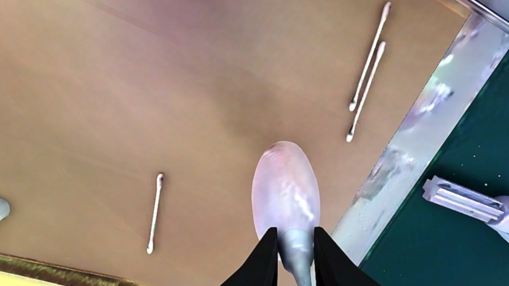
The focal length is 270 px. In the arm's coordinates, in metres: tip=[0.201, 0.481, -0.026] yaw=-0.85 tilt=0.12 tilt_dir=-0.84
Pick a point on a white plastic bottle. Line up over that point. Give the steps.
White plastic bottle: at (276, 204)
Going straight down, the gripper lands at: (281, 171)
Gap right in the image: about -0.006 m
Gap up in the image: about 0.012 m (measured in the arm's xy plane; from this camera angle, the point appears below the landing spot)
Image right, in the arm's axes = (cos(yaw), sin(yaw)) = (cos(-0.85), sin(-0.85)) = (0.660, -0.751)
Image up, in the arm's axes = (-sin(yaw), cos(yaw)) = (0.751, 0.660)
Move = gap right * image right + gap up * image up = -0.006 * (0.660, -0.751) + 0.012 * (0.751, 0.660) = (0.005, 0.012) m
New position = tip + move = (0.201, 0.481) + (0.005, 0.012) = (0.206, 0.493) m
Length of the move = sqrt(0.005^2 + 0.012^2) = 0.013 m
Lined up before moving (within 0.02 m)? 0.013 < 0.02, so yes
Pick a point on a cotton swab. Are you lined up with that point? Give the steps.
Cotton swab: at (381, 46)
Going straight down, the gripper lands at: (281, 171)
Gap right in the image: about 0.070 m
Gap up in the image: about 0.069 m
Image right, in the arm's axes = (cos(yaw), sin(yaw)) = (cos(-0.85), sin(-0.85)) = (0.660, -0.751)
Image up, in the arm's axes = (-sin(yaw), cos(yaw)) = (0.751, 0.660)
Move = gap right * image right + gap up * image up = 0.070 * (0.660, -0.751) + 0.069 * (0.751, 0.660) = (0.098, -0.007) m
New position = tip + move = (0.201, 0.481) + (0.098, -0.007) = (0.299, 0.474) m
Length of the move = sqrt(0.098^2 + (-0.007)^2) = 0.098 m
Lined up (within 0.02 m)? 0.098 >= 0.02, so no
